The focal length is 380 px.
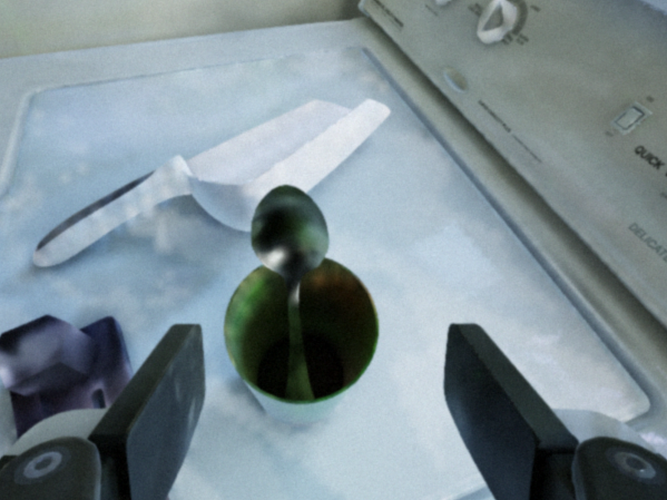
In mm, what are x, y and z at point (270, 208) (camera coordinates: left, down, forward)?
(29, -19, 165)

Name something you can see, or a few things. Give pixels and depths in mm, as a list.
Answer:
- metal spoon (293, 234): 182 mm
- scoop (336, 134): 302 mm

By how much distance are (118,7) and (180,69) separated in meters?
0.167

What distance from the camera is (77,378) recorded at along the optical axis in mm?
229

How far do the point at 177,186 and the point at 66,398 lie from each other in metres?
0.155

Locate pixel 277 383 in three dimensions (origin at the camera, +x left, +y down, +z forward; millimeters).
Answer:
(37, 86, 252)

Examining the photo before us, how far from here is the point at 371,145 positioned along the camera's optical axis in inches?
15.51

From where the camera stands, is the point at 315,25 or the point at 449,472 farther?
the point at 315,25

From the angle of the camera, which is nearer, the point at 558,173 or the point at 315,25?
the point at 558,173

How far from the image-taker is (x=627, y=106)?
294 millimetres

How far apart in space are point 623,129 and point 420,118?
0.673 feet

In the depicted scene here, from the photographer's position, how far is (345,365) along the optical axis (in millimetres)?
248

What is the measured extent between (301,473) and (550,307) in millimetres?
219

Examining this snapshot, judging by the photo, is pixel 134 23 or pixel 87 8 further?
pixel 134 23

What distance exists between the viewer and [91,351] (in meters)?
0.241

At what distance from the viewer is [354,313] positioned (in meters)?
0.207

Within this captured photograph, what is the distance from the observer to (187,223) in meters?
0.318

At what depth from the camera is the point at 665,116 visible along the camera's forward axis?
27.7 cm
